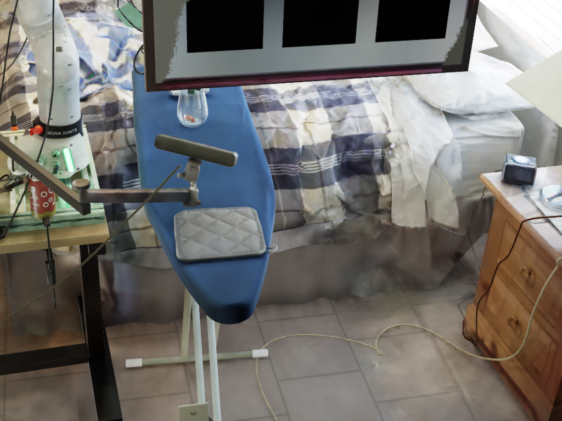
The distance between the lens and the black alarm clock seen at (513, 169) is 3.0 meters.
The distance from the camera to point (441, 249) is 3.6 meters.
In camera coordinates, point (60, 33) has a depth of 2.4 meters.
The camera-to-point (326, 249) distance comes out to 3.5 meters.
